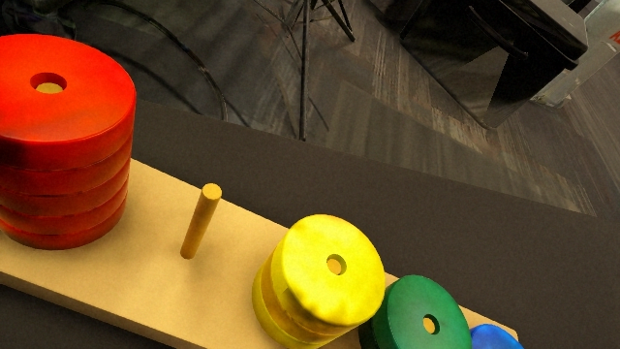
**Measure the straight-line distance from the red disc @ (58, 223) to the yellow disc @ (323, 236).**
approximately 0.075 m

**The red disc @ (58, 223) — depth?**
approximately 0.097 m

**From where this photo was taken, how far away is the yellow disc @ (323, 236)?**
approximately 0.115 m

